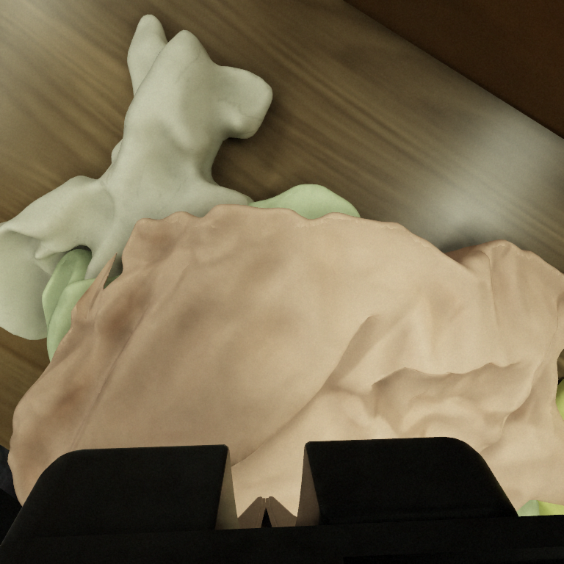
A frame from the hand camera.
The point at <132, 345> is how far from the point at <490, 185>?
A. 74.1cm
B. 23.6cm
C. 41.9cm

B

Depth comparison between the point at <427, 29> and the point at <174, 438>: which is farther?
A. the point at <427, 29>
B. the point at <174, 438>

A

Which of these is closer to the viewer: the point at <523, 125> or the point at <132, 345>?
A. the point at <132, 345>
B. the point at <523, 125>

A

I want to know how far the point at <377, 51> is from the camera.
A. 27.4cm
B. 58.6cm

A

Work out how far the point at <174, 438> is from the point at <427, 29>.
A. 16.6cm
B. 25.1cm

B

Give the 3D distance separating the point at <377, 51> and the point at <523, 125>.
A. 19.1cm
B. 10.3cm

B

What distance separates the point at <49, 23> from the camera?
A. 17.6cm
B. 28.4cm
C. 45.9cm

B

